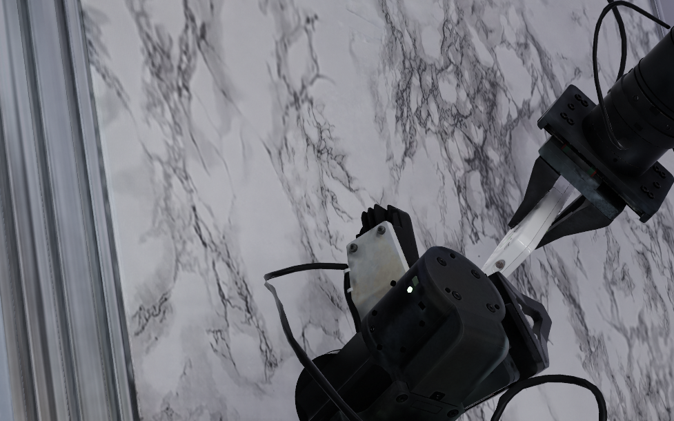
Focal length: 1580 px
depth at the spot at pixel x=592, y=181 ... 42.7 inches
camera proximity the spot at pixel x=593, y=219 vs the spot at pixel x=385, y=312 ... The spot at pixel x=385, y=312
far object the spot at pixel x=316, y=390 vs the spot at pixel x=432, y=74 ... The spot at pixel x=432, y=74
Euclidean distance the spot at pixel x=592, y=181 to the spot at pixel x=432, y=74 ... 10.8 inches
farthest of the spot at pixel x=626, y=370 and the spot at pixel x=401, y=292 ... The spot at pixel x=626, y=370
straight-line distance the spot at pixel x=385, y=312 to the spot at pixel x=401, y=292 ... 0.6 inches
